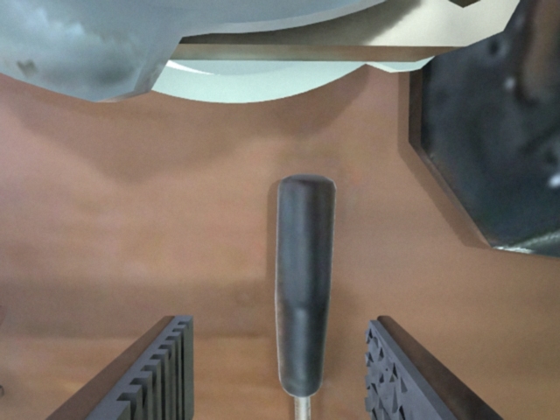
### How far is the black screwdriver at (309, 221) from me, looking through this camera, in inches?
3.9

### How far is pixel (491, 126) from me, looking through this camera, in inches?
3.9

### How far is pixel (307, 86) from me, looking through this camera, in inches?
2.8

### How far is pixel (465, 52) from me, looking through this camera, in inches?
3.6

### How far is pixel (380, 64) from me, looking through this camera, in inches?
2.8

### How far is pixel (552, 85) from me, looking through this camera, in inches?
3.7

